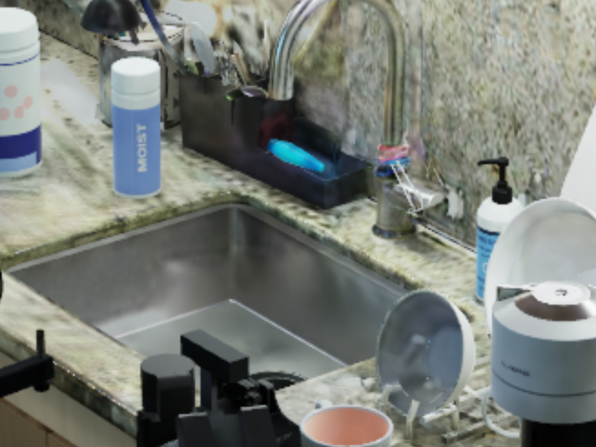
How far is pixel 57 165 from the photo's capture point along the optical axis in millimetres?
4689

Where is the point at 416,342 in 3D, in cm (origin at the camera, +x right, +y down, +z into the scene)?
(13.6, 13.6, 403.3)

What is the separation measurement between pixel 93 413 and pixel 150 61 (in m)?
0.59

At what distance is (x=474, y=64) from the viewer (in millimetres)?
4345

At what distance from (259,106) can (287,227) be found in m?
0.17

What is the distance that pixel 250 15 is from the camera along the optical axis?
4712 mm

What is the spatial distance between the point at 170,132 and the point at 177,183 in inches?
6.95

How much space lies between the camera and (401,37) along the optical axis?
14.351 ft

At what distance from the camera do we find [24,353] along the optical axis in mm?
4185

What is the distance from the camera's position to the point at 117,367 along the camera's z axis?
413.5 centimetres

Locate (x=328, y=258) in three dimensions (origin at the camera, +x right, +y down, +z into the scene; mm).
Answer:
(39, 44, 4462)

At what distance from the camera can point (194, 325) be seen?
4.59 metres

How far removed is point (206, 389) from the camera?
3.76 meters

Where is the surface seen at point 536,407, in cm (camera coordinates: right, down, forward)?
(24.2, 18.6, 356.2)

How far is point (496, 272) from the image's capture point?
414.5cm
